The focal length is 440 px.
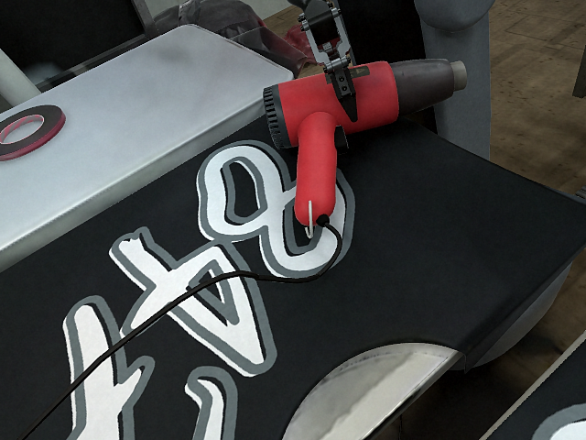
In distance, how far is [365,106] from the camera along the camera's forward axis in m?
0.48

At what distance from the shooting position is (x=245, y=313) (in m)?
0.40

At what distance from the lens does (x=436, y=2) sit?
1.733 ft

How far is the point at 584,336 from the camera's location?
0.32 meters

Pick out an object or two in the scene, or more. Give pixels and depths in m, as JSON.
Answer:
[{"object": "red heat gun", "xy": [299, 111], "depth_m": 0.480}, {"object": "heat gun cable", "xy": [206, 283], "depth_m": 0.319}]

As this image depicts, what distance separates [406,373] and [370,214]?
0.558ft

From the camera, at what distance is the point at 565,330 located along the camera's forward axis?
110.7 centimetres

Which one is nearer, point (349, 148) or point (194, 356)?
point (194, 356)

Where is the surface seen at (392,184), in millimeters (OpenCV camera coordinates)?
(107, -38, 473)

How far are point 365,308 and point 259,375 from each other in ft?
0.34

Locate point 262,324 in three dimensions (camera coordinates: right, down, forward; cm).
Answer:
(-2.7, 9.2, 38.9)

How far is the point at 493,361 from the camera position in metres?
1.09

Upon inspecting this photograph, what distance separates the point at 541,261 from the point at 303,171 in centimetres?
22.9

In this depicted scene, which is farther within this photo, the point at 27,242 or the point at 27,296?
the point at 27,242

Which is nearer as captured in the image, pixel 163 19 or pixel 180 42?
pixel 180 42

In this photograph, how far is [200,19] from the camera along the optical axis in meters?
1.97

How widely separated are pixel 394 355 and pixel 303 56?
5.965 feet

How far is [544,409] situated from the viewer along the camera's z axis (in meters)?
0.29
